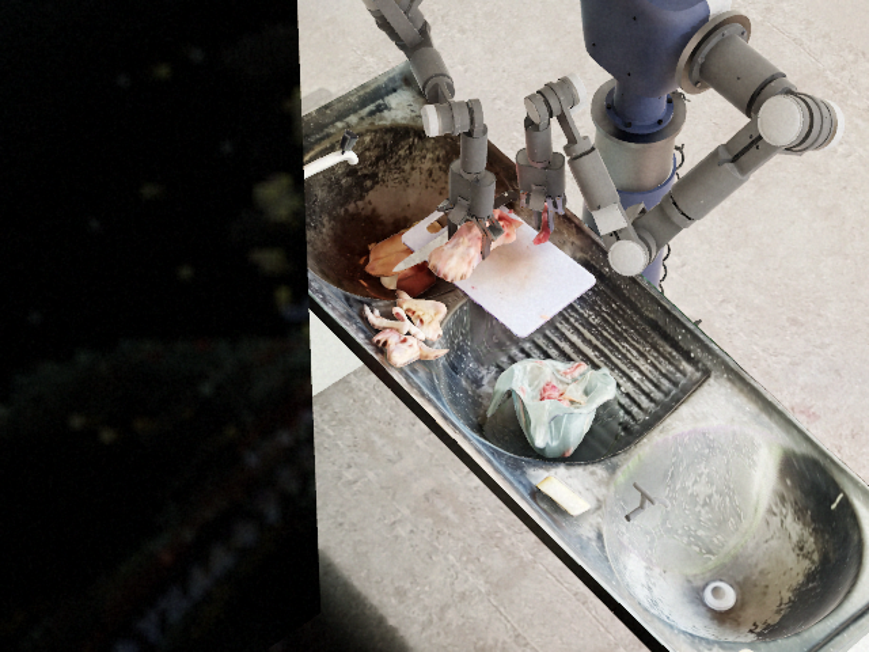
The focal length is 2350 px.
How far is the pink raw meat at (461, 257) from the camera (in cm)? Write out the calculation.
Physical span: about 7.5 cm
Edges: (448, 241), (473, 271)
Span in the image = sqrt((473 - 448)^2 + (271 - 241)^2) = 39 px
Depth = focal length * physical span / span in the image = 2350 * 7.5 / 39 = 451.9 cm
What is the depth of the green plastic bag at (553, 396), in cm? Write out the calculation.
Physical span: about 17.9 cm
Edges: (512, 366), (590, 423)
Span in the image = sqrt((590 - 512)^2 + (423 - 366)^2) = 97 px
Depth = focal length * physical span / span in the image = 2350 * 17.9 / 97 = 433.7 cm
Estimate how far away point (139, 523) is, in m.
4.234
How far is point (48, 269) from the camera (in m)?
3.574
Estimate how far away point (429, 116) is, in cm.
413.3
